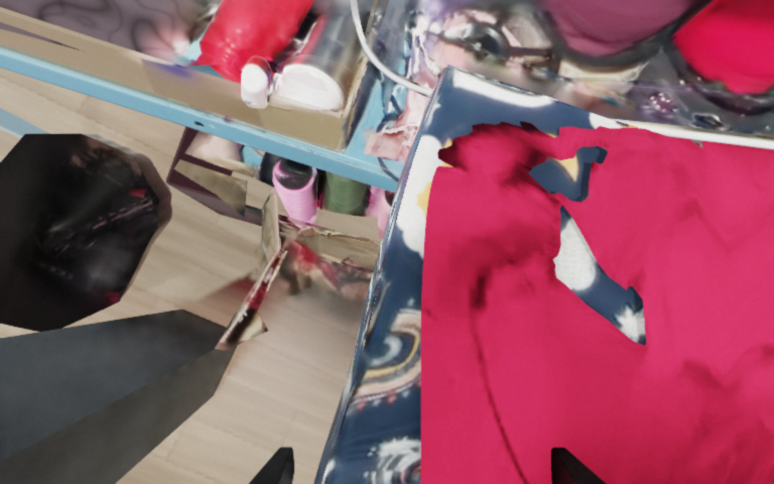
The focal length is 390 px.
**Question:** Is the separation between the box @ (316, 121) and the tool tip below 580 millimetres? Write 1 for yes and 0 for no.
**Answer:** 1

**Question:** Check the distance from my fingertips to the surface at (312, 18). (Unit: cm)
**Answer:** 29.9

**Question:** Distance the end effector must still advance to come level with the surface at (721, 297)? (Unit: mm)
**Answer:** 29

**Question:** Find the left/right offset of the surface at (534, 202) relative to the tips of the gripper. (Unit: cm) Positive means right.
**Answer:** 4.1

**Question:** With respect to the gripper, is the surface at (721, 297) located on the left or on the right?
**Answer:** right

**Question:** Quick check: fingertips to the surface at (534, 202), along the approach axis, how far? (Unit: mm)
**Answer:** 33

